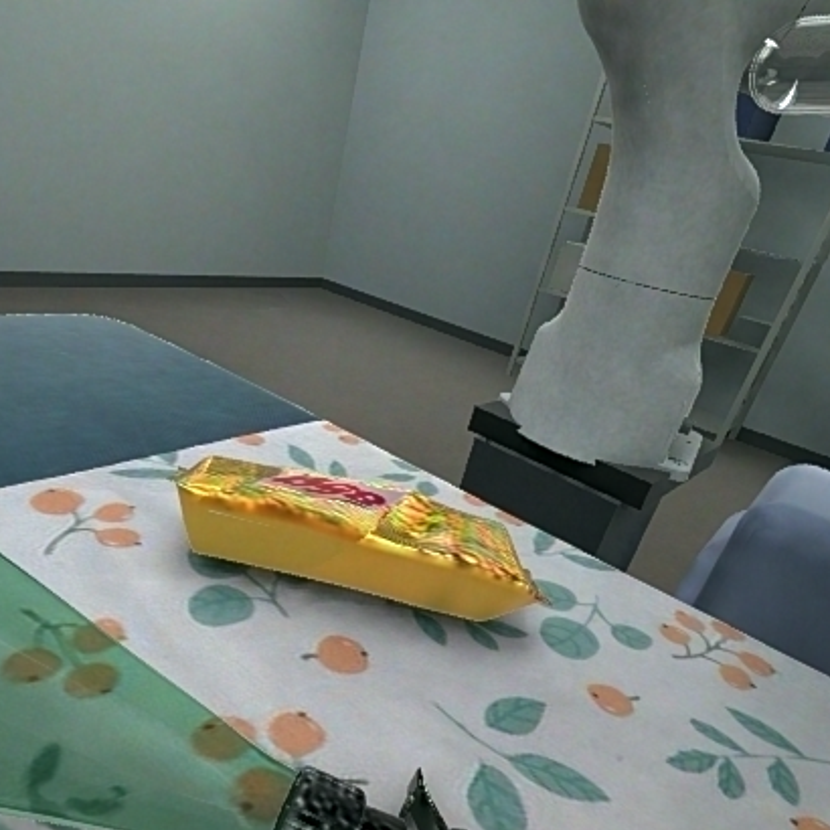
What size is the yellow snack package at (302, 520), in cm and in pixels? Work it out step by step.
True size: about 16.9 cm
Edges: (178, 490), (532, 576)
Size in the image = sqrt((532 - 178)^2 + (576 - 490)^2) = 364 px
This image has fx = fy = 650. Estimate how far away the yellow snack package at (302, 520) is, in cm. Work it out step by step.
Depth = focal length * true size / size in the image = 650 * 16.9 / 364 = 30.2 cm
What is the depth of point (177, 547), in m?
0.346
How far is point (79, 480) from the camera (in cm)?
38.7
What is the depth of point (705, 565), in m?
0.616
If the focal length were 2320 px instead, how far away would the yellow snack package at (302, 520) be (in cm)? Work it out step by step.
Depth = focal length * true size / size in the image = 2320 * 16.9 / 364 = 107.7 cm
